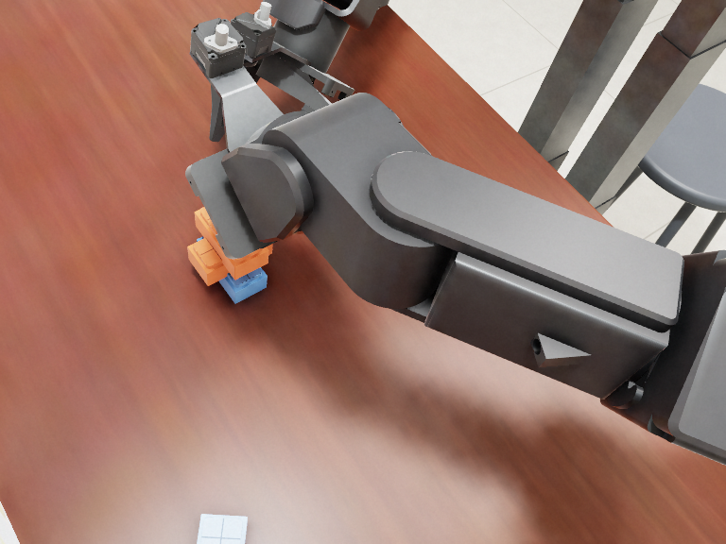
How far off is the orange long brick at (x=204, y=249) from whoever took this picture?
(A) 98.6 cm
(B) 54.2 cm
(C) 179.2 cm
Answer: (B)
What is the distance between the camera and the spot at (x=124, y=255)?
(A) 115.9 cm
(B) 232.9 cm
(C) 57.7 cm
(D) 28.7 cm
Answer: (C)
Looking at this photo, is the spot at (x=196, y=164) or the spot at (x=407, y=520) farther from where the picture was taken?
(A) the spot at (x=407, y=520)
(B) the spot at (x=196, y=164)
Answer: (A)
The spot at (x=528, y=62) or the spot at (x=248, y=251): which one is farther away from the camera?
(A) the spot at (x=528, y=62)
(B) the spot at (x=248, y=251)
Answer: (A)
